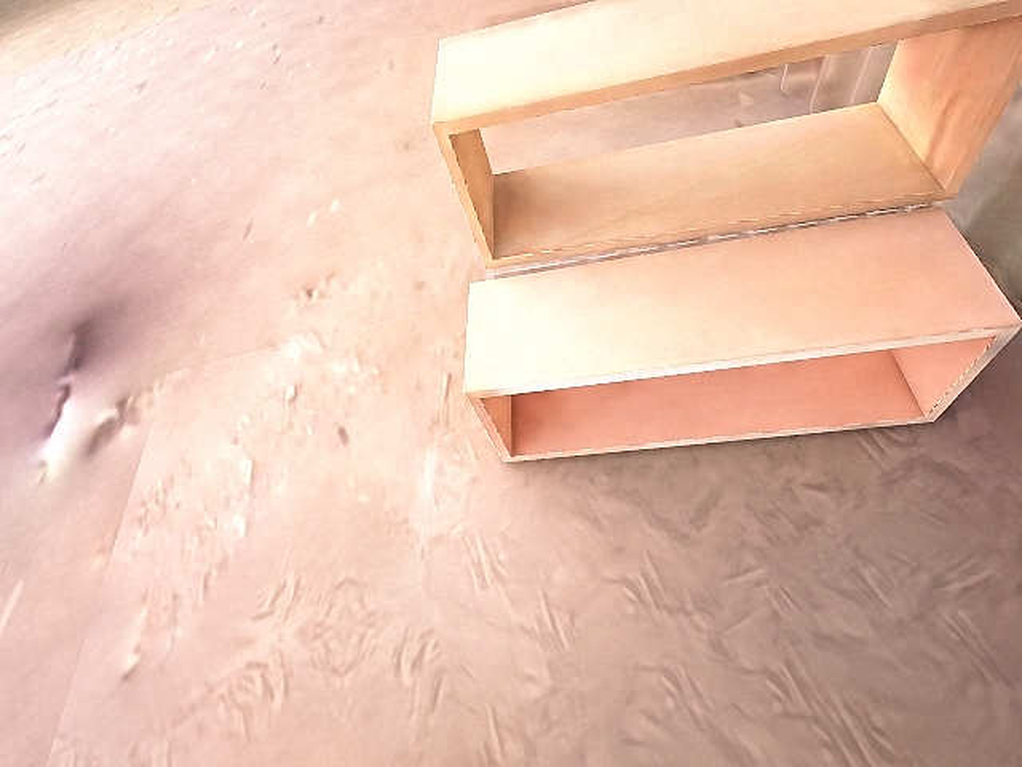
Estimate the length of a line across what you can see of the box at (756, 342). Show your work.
Real size: about 39.6 cm
Endpoints: (463, 391), (1007, 301)
Size in pixels = sqrt((1007 - 463)^2 + (391 - 301)^2) = 551 px
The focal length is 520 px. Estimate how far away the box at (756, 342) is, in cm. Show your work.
Depth = focal length * real size / size in pixels = 520 * 39.6 / 551 = 37.4 cm
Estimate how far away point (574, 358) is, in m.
0.417
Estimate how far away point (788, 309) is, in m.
0.397
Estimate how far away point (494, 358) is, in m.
0.436
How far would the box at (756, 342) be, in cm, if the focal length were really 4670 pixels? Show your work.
Depth = focal length * real size / size in pixels = 4670 * 39.6 / 551 = 335.6 cm
